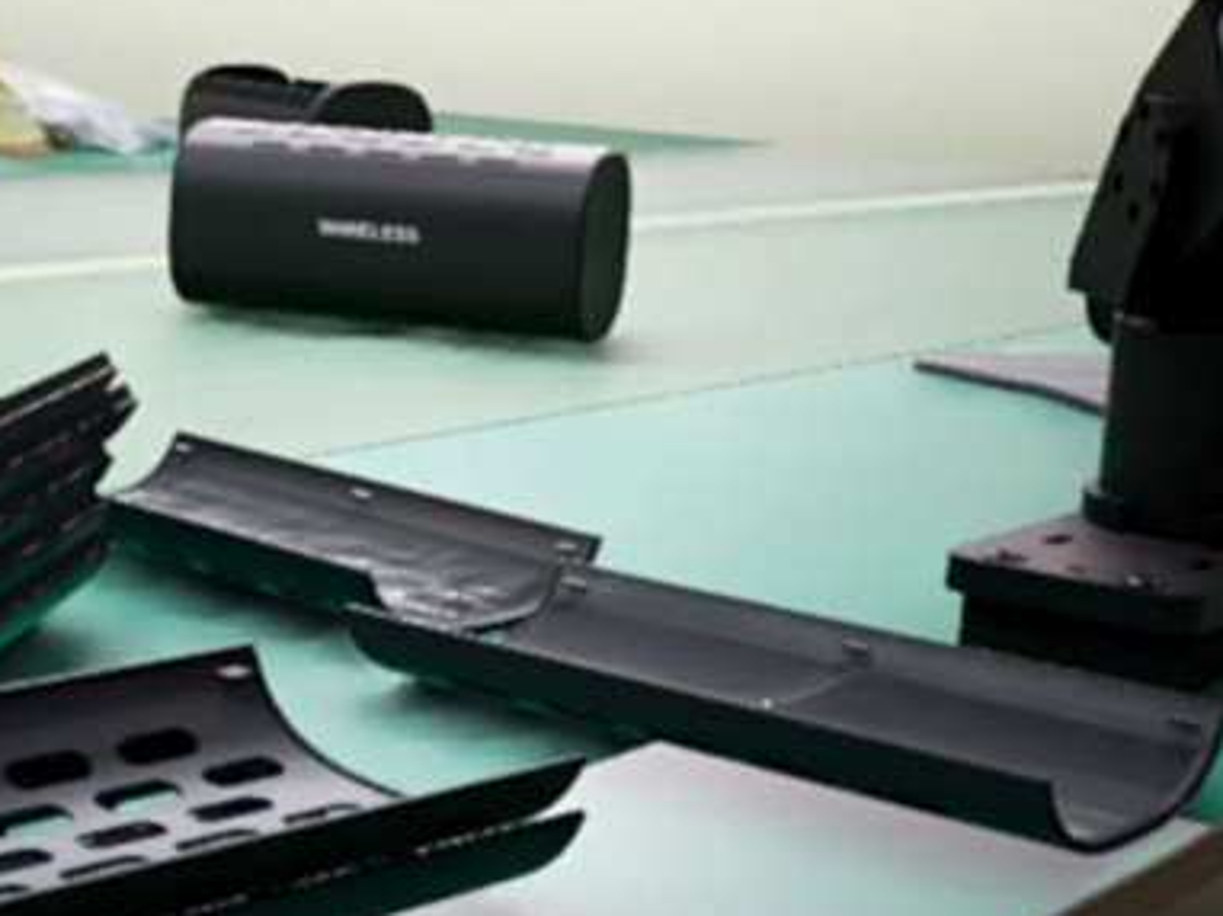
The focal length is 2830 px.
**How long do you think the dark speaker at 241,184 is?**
220 millimetres.

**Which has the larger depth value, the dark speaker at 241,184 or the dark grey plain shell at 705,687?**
The dark speaker.

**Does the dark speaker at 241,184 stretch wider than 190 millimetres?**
Nope.

